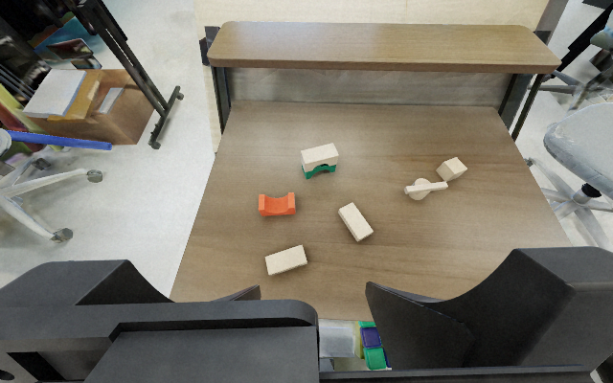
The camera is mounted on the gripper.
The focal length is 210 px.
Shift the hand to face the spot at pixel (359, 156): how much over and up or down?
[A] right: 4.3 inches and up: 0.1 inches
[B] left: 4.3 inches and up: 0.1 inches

A

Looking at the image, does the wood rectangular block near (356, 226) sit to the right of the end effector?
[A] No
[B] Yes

B

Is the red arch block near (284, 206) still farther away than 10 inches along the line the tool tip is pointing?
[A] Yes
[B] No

B

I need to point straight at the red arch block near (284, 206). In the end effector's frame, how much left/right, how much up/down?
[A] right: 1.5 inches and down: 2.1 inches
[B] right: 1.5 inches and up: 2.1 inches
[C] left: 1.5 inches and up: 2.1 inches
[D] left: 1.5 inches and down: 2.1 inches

D

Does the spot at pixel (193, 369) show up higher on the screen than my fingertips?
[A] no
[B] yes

A

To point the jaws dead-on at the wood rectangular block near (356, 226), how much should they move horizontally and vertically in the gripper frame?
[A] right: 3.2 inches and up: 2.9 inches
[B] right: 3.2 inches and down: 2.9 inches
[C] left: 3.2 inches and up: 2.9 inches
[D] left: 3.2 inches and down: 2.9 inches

B

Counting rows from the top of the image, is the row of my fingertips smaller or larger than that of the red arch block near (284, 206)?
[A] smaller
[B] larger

B

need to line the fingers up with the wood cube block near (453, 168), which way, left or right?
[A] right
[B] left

A

